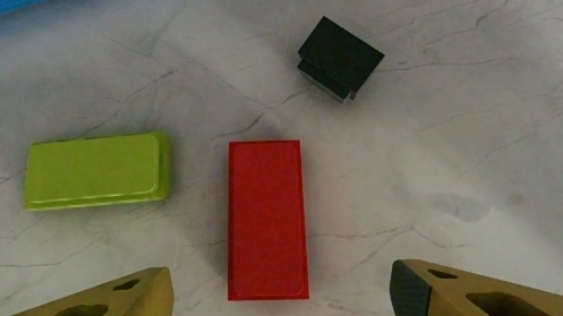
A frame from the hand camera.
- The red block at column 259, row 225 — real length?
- My estimate is 6.1cm.
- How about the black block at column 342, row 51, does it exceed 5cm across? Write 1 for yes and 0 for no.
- 0
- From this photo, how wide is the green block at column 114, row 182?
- roughly 3.1cm
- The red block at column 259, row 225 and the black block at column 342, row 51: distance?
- I'd say 8.1cm.
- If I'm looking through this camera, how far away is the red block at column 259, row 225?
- Looks like 12.4cm.
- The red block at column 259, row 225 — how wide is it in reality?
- Something like 3.2cm.
